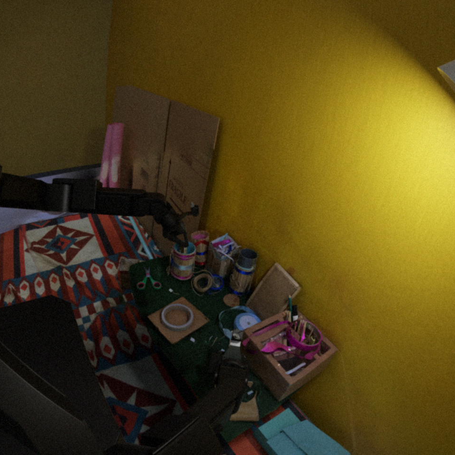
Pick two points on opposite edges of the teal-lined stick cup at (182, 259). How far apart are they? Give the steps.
True span ≈ 8.6 cm
Endpoints: (169, 257), (194, 262)
Apparent span = sqrt((194 - 169)^2 + (262 - 257)^2) = 25 px
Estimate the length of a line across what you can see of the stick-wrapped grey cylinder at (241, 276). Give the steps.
True span ≈ 16.8 cm
Endpoints: (236, 295), (249, 248)
Apparent span = sqrt((249 - 236)^2 + (295 - 248)^2) = 49 px
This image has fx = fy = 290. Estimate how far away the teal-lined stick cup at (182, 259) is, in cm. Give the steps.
Depth = focal length * true span / apparent span = 290 * 8.6 / 25 = 99.8 cm
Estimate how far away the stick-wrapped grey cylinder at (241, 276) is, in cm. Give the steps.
Depth = focal length * true span / apparent span = 290 * 16.8 / 49 = 99.4 cm
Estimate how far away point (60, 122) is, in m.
2.128
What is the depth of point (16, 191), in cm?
59.9
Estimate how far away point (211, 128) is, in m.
0.997
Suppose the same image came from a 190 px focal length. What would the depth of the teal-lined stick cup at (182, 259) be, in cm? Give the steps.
Depth = focal length * true span / apparent span = 190 * 8.6 / 25 = 65.4 cm
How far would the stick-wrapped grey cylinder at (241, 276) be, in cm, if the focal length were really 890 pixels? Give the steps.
Depth = focal length * true span / apparent span = 890 * 16.8 / 49 = 305.1 cm
